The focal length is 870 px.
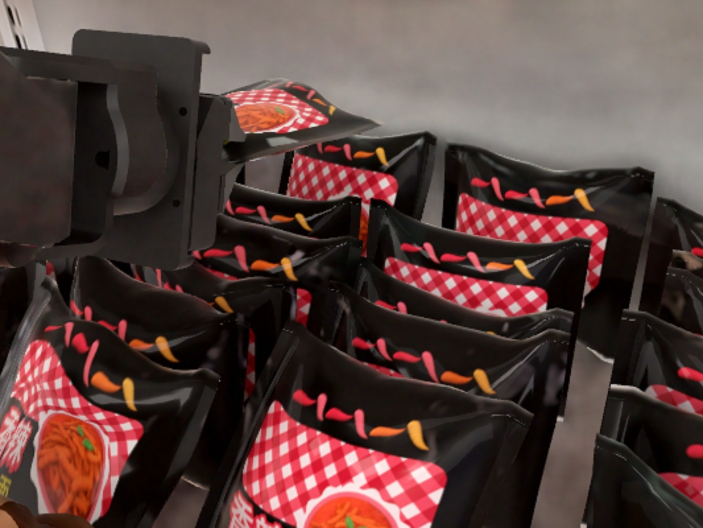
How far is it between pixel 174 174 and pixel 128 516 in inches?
6.90

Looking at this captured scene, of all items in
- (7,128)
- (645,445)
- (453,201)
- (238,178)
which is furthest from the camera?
(238,178)

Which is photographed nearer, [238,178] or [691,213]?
[691,213]

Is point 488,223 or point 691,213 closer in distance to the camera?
point 691,213

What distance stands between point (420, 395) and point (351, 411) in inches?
1.33

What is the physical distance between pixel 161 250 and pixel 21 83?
17.2 centimetres

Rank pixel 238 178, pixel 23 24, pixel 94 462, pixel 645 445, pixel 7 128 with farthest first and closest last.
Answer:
pixel 23 24 → pixel 238 178 → pixel 94 462 → pixel 645 445 → pixel 7 128

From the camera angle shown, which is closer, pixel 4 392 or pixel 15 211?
pixel 15 211

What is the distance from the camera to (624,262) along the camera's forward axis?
1.793 ft

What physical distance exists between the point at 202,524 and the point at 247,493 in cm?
4.9

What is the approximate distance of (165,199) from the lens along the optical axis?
385mm

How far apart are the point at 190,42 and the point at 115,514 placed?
0.762ft

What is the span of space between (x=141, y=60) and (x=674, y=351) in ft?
0.940

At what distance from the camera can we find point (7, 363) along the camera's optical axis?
514mm

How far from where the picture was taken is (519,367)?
1.436 feet

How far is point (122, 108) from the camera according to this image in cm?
33.4

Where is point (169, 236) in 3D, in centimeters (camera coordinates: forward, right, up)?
(38.7, -8.1, 1.2)

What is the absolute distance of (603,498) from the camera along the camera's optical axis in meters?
0.365

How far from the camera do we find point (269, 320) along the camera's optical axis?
0.492m

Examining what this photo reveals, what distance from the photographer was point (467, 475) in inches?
15.88

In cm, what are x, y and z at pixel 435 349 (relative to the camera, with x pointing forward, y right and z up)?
(45.4, 4.4, -4.4)

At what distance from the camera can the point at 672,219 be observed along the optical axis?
20.72 inches

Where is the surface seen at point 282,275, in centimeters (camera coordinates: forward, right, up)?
(51.4, -4.0, -0.7)
